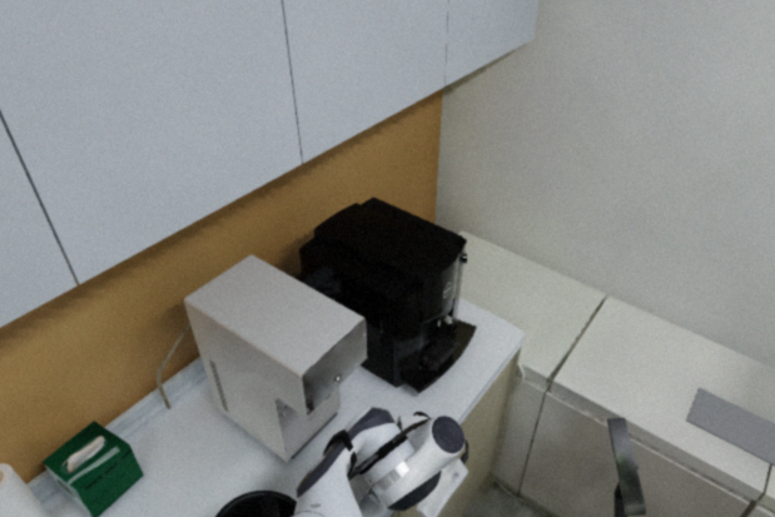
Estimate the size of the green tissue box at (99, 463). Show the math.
True span ≈ 16.5 cm
Edges: (65, 493), (125, 441)
Span in the image = √((125 - 65)² + (493 - 441)²) = 79 px
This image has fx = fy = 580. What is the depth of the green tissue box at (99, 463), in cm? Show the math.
Distance = focal length × true span / span in the image = 580 × 16.5 / 79 = 121.1 cm
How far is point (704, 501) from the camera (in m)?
1.58
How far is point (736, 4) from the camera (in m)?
1.36
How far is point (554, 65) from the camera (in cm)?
169.6
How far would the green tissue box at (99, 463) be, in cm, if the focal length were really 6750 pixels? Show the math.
Distance = focal length × true span / span in the image = 6750 × 16.5 / 79 = 1409.8 cm
